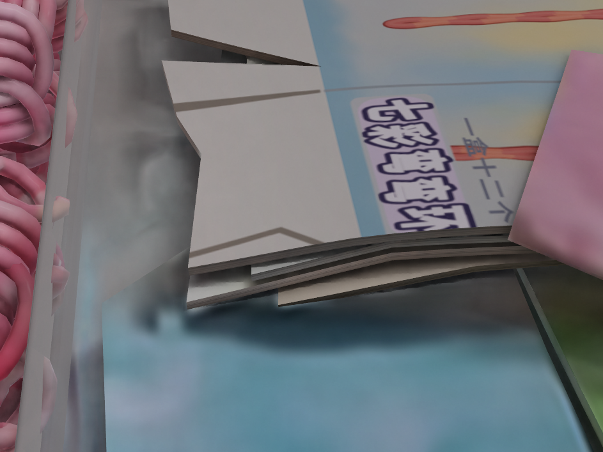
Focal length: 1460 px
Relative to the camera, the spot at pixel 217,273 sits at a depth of 573 millimeters.
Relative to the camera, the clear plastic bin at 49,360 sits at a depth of 387 millimeters.
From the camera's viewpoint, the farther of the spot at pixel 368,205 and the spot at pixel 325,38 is the spot at pixel 325,38.
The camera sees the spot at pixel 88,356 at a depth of 585 millimeters.
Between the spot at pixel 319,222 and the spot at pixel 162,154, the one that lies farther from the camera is the spot at pixel 162,154.
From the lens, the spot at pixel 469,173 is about 595 millimeters away.
